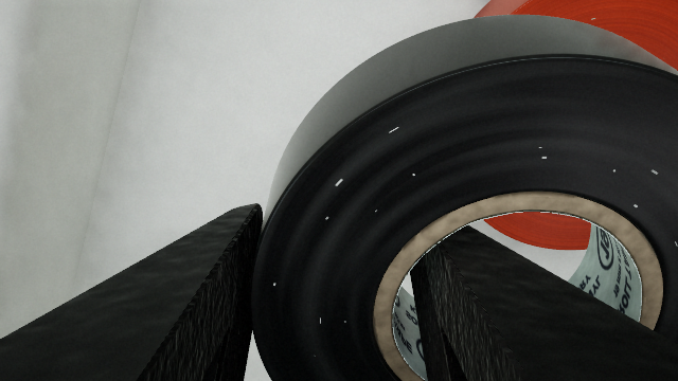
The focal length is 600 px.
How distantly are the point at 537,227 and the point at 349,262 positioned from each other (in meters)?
0.104

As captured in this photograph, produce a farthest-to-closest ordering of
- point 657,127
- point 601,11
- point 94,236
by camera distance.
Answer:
point 94,236, point 601,11, point 657,127

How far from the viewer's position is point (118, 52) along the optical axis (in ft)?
0.500

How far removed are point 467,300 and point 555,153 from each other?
0.019 metres

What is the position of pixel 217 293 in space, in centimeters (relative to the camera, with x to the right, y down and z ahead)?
(-1.4, 1.2, 6.9)

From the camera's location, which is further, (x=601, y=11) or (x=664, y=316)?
(x=601, y=11)

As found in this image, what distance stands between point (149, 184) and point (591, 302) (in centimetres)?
14.6

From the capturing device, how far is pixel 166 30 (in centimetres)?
15.8

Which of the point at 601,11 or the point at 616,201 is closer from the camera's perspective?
the point at 616,201

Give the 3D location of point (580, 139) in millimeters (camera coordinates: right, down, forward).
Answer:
(26, -6, 66)

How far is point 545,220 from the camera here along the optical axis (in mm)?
163

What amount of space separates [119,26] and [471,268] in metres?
0.116

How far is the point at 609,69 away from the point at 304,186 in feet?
0.115

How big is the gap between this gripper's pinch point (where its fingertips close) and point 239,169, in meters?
0.091

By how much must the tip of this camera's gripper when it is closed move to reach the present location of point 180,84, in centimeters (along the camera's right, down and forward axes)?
(-4.3, -3.9, 7.2)

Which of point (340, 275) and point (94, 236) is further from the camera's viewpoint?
point (94, 236)

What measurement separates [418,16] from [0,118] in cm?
10.2

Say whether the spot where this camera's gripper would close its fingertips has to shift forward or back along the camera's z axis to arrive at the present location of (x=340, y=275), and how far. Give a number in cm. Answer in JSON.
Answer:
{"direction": "back", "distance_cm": 1.7}

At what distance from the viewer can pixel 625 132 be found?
66mm

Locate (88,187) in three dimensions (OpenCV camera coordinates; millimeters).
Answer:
(-72, -1, 172)

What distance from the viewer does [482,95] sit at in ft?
0.209

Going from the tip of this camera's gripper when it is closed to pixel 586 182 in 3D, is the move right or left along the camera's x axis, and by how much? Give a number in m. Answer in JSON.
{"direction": "right", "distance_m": 0.029}

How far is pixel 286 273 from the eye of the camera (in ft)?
0.247

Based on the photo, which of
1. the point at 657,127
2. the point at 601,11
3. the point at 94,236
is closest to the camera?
the point at 657,127

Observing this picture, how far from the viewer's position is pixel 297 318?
0.259ft

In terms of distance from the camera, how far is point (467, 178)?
0.225 feet

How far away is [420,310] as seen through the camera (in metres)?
0.087
